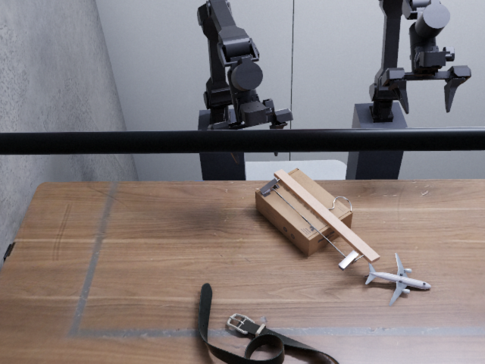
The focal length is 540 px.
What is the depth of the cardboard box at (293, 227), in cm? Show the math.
Real span ≈ 21.7 cm
Edge pixels: (256, 191), (318, 250)
Apparent span = √((318 - 256)² + (250 - 191)²) = 86 px
Distance = focal length · real span / apparent span = 540 · 21.7 / 86 = 136.3 cm
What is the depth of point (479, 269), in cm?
124.2
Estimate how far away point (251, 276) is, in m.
1.256
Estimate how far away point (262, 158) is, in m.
2.577
